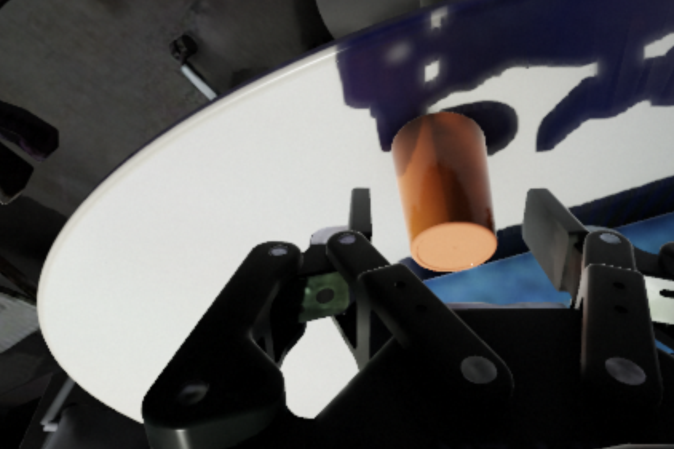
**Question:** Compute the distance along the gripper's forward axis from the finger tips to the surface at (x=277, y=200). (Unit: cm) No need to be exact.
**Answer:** 4 cm

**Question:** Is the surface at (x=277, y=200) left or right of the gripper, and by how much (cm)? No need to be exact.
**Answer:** left 8 cm

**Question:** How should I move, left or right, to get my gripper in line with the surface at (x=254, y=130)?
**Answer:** left

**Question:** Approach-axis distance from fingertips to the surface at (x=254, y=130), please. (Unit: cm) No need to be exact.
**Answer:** 2 cm

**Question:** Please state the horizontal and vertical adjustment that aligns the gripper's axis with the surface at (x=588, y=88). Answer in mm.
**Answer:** right 54 mm, up 43 mm

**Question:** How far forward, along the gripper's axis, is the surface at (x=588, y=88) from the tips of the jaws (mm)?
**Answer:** 14 mm

